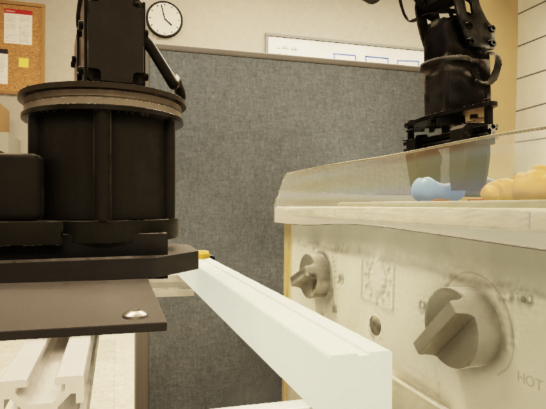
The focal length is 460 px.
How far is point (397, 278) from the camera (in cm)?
29.6
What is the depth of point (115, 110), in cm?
24.4
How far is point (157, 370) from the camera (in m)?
0.599
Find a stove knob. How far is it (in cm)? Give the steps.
Location: (470, 326)
Edge pixels: (449, 366), (476, 289)
Span in pixels = √((476 - 449)² + (366 - 289)²) = 82 px
Physical span ≈ 4.1 cm
Distance from the camera = focal length × physical span / span in pixels = 460 × 4.1 / 82 = 23.0 cm
